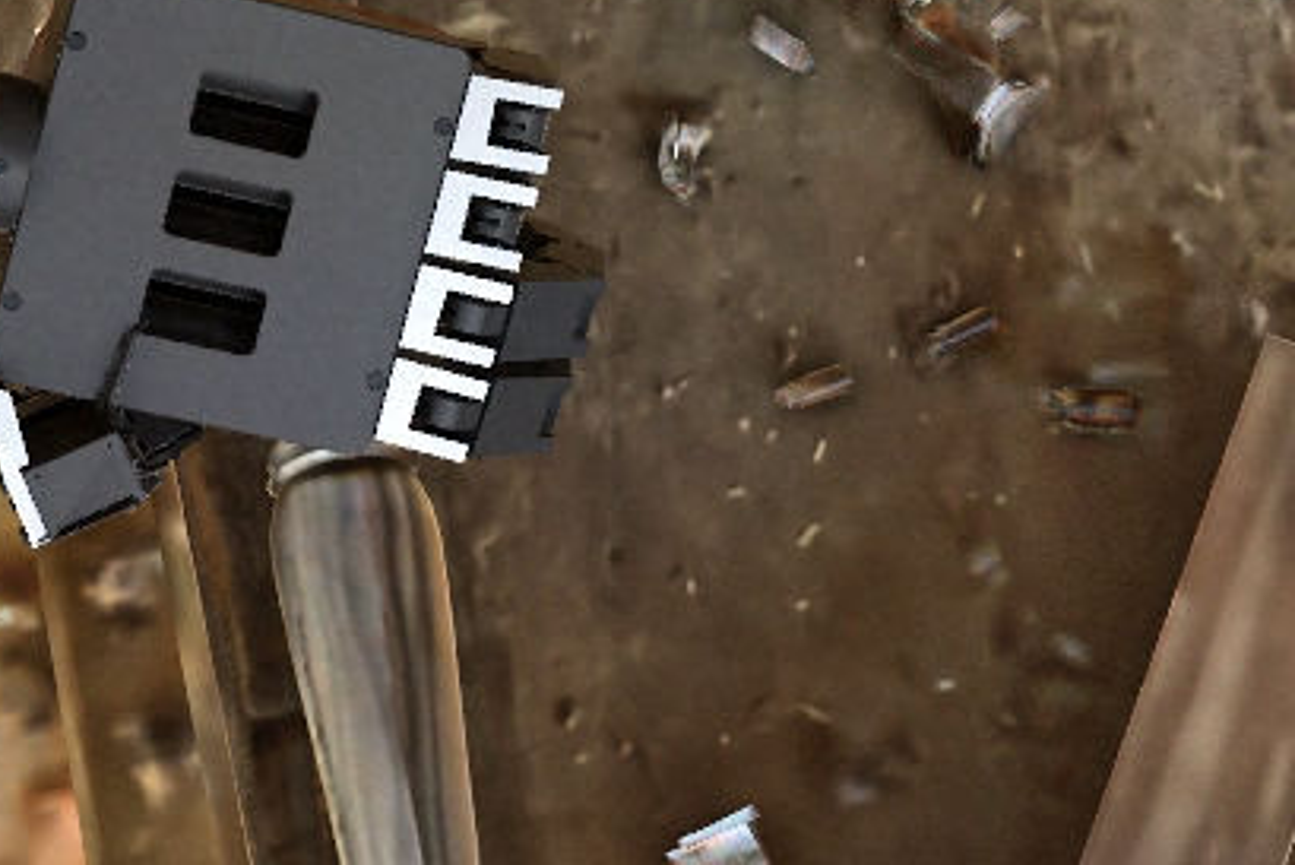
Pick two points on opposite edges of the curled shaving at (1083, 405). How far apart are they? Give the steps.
Real span ~ 2.7 cm
Edges: (1048, 405), (1129, 405)
Span in the image = 1129 - 1048 = 81 px
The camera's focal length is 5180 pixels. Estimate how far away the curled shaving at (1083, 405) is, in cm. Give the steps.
Depth = focal length * real span / span in the image = 5180 * 2.7 / 81 = 172.7 cm
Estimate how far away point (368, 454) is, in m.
1.657
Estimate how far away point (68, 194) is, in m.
1.481
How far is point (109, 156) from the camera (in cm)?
148.1
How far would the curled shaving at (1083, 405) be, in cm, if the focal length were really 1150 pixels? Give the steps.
Depth = focal length * real span / span in the image = 1150 * 2.7 / 81 = 38.3 cm
